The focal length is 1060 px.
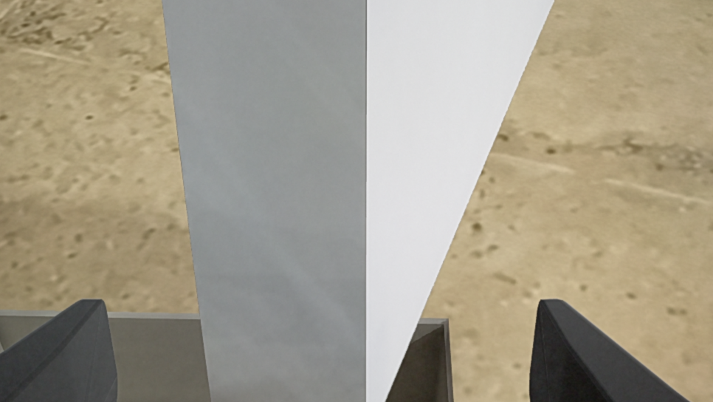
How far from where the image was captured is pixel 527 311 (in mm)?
537

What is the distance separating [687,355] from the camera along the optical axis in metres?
0.519

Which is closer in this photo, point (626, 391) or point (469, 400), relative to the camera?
point (626, 391)

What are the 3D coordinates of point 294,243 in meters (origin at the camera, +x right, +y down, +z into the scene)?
(-0.008, 0.006, 0.140)

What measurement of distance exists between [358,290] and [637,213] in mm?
468

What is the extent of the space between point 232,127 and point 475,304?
0.419 metres

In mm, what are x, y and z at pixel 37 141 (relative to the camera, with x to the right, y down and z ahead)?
(-186, -35, 620)

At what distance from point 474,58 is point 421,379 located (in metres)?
0.298

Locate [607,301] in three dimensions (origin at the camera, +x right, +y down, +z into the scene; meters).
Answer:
(0.128, 0.051, 0.541)

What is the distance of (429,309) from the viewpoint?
53.7cm

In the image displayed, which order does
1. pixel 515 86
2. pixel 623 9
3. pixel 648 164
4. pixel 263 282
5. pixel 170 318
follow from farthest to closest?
pixel 623 9 > pixel 648 164 > pixel 170 318 > pixel 515 86 > pixel 263 282

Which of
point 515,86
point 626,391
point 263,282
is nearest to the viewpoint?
point 626,391

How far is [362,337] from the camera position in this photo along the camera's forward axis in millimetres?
145

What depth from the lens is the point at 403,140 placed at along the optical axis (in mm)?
149

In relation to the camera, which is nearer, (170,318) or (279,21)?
(279,21)

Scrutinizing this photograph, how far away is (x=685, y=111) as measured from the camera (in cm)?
64.0

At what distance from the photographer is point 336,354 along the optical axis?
0.148 meters

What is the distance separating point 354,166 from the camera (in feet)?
0.430

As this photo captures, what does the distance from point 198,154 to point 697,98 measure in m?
0.563

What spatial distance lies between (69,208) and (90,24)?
0.537 feet

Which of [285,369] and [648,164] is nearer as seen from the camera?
[285,369]

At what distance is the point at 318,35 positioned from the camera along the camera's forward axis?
12.3cm

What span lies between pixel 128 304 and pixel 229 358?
397 millimetres
